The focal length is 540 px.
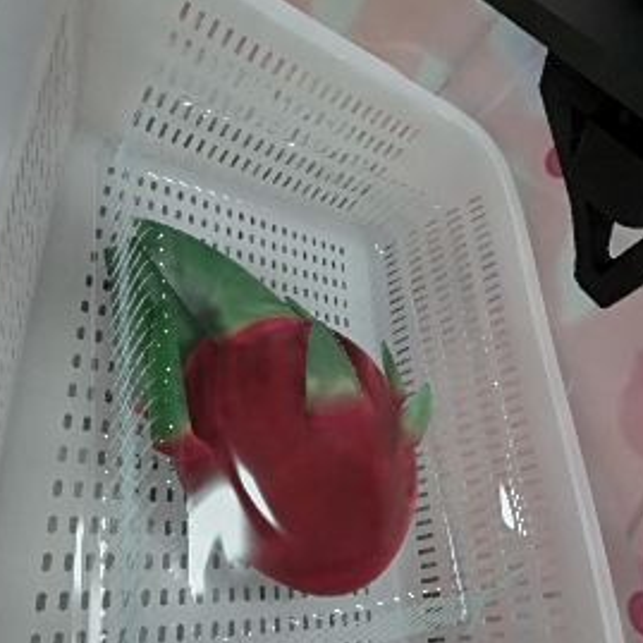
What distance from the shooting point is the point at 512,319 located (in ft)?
0.933

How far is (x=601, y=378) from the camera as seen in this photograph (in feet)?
0.864

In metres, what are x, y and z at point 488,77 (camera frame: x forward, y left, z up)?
(0.357, -0.114, 0.155)

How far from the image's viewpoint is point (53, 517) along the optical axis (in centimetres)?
22.4

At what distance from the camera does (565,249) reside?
29.4 centimetres

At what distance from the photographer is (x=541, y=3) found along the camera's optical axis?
102 mm

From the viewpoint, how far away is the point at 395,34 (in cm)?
41.3

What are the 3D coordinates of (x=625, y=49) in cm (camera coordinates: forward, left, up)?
(9.1, -5.3, 4.6)

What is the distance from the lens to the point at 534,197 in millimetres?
315

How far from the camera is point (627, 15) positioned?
0.321 ft

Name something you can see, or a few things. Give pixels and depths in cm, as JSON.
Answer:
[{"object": "clear box", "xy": [235, 402], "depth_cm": 15.9}]
